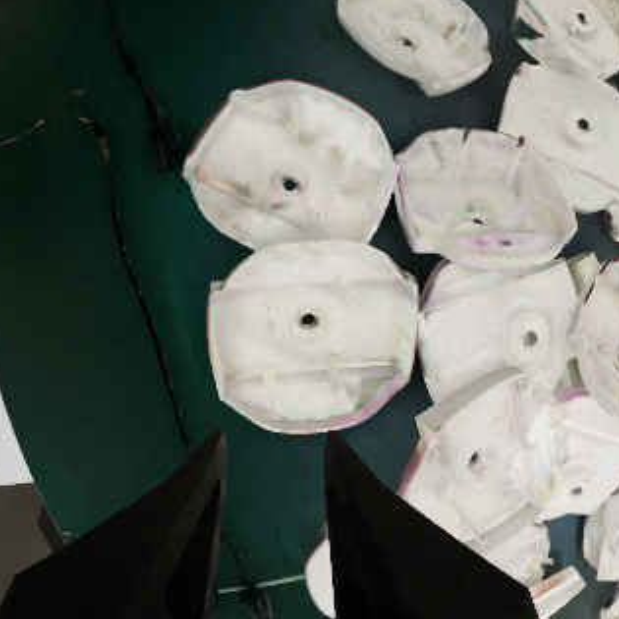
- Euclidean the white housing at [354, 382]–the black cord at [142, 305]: 13.4 centimetres.
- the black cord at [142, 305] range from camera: 20.7 centimetres.
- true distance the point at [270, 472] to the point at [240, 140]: 20.6 centimetres.
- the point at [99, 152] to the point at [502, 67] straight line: 32.3 centimetres.
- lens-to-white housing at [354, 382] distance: 20.1 centimetres.
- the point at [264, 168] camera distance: 20.2 centimetres.
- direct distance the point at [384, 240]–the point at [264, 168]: 8.5 centimetres.
